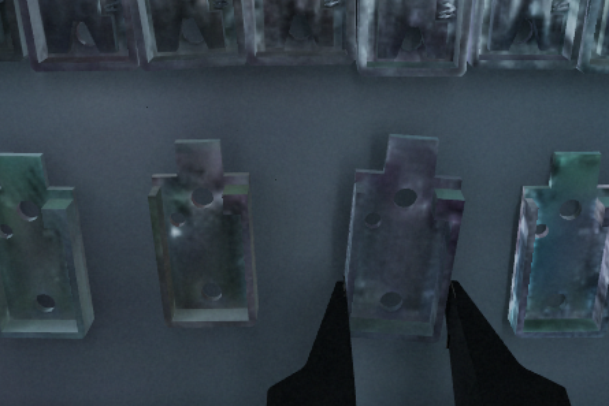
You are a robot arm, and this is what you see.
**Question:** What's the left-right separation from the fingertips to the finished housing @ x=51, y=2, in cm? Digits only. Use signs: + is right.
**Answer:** -5.8

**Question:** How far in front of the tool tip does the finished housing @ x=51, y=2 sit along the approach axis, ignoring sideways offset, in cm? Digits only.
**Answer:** 1.4

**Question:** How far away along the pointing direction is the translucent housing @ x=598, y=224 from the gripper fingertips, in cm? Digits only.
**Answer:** 1.1

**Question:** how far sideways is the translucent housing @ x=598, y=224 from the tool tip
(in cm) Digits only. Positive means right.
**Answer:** 4.1

